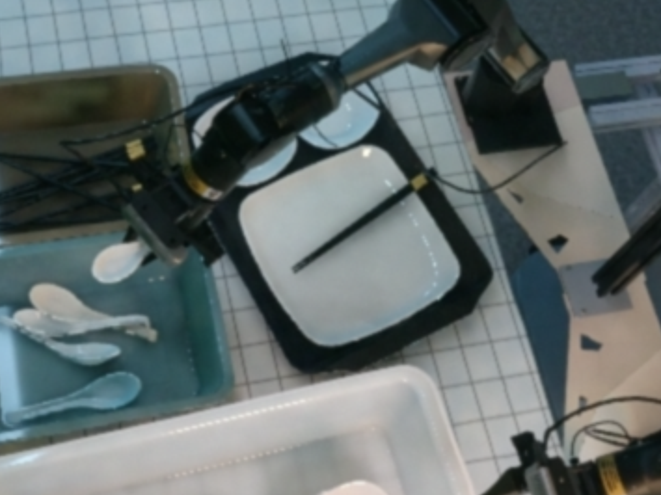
The white plate at [354, 270] lies at roughly 1.48 m from the camera.
The camera is separated from the spoon at [121, 265] by 1.29 m.
The point at [431, 294] sits 1.47 m from the camera.
The point at [211, 166] sits 1.18 m from the camera.
The point at [41, 17] appears at a camera distance of 1.57 m.
